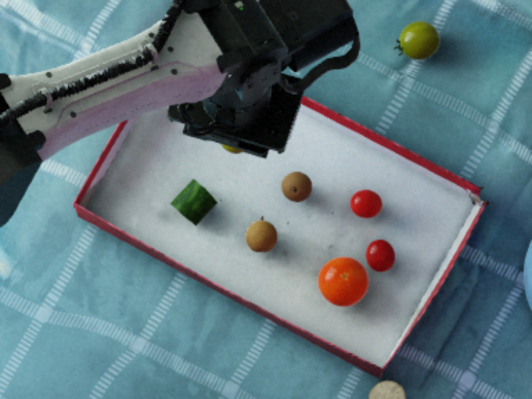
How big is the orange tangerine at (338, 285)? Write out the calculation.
Actual size: about 4.4 cm
Edges: (325, 299), (361, 263)
Apparent size = sqrt((361 - 325)^2 + (299 - 263)^2) = 51 px
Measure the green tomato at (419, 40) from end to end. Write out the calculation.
Actual size: about 3.6 cm
Edges: (400, 34), (438, 47)
Apparent size = sqrt((438 - 400)^2 + (47 - 34)^2) = 40 px
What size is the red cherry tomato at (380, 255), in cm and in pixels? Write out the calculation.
Actual size: about 2.9 cm
Edges: (380, 240), (380, 272)
Apparent size = 272 - 240 = 32 px
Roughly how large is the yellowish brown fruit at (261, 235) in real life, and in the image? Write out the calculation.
Actual size: about 2.7 cm
Edges: (250, 247), (272, 225)
Apparent size = sqrt((272 - 250)^2 + (247 - 225)^2) = 31 px
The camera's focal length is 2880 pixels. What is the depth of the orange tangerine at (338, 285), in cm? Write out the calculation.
Depth = focal length * actual size / apparent size = 2880 * 4.4 / 51 = 248.5 cm
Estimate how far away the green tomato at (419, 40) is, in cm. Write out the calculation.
Depth = focal length * actual size / apparent size = 2880 * 3.6 / 40 = 259.2 cm
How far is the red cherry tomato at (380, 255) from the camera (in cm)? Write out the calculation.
Depth = focal length * actual size / apparent size = 2880 * 2.9 / 32 = 261.0 cm
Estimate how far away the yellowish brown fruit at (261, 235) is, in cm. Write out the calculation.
Depth = focal length * actual size / apparent size = 2880 * 2.7 / 31 = 250.8 cm
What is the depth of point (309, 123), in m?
2.572
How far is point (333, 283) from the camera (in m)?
2.495
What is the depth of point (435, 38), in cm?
257.1
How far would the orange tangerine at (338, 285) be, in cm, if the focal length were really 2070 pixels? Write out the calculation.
Depth = focal length * actual size / apparent size = 2070 * 4.4 / 51 = 178.6 cm
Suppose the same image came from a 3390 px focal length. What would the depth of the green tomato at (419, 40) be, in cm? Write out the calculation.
Depth = focal length * actual size / apparent size = 3390 * 3.6 / 40 = 305.1 cm
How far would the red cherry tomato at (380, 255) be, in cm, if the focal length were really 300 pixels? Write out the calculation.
Depth = focal length * actual size / apparent size = 300 * 2.9 / 32 = 27.2 cm
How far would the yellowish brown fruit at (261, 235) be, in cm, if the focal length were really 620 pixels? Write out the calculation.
Depth = focal length * actual size / apparent size = 620 * 2.7 / 31 = 54.0 cm
